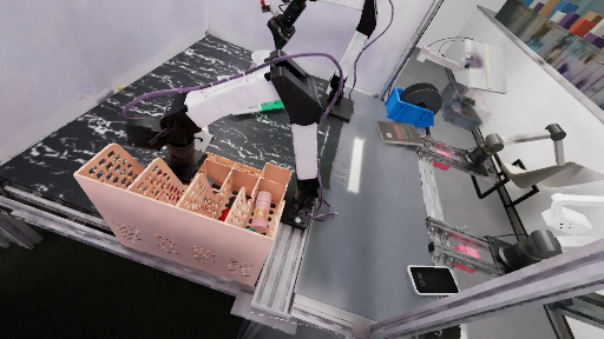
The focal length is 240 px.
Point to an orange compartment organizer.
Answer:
(202, 236)

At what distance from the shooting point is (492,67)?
45.38 inches

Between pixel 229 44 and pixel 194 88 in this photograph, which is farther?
pixel 229 44

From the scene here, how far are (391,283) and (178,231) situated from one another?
1.901 feet

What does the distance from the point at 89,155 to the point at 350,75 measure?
1.22 m

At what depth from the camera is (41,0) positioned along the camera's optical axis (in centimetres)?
59.4

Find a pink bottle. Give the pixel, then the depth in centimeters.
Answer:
(261, 203), 69.4 centimeters

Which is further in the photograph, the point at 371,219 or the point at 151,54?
the point at 151,54

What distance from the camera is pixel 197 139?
64.3cm

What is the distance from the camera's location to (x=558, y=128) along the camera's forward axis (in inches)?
38.46

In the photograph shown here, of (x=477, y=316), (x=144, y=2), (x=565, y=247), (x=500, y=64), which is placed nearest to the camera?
(x=477, y=316)

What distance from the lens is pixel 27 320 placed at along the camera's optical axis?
66.4 cm

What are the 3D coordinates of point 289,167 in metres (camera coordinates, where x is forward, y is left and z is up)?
(0.873, 0.044, 0.006)

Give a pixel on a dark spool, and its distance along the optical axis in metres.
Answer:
(419, 92), 1.176 metres

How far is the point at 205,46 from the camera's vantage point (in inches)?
49.48

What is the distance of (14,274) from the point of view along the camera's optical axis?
717mm

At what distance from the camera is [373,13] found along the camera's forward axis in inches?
34.09

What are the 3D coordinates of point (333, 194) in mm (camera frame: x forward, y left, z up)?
(848, -109, -88)

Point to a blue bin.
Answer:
(409, 117)

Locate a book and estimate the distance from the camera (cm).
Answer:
(395,134), 115.5 cm

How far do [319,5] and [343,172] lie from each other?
0.84 m

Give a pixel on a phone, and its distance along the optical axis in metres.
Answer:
(445, 285), 0.724 metres

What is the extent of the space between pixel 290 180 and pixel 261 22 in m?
0.97
